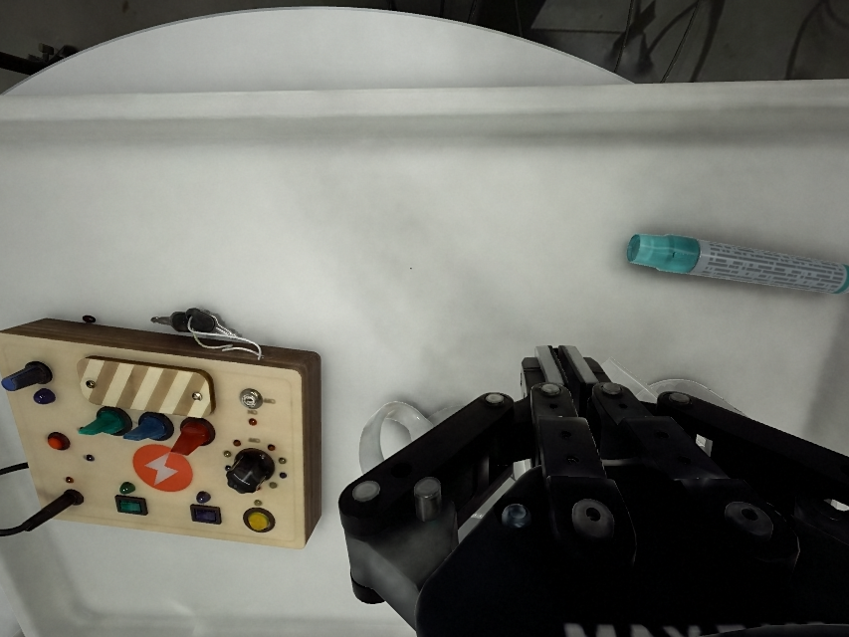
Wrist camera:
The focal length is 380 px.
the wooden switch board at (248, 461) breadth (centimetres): 20
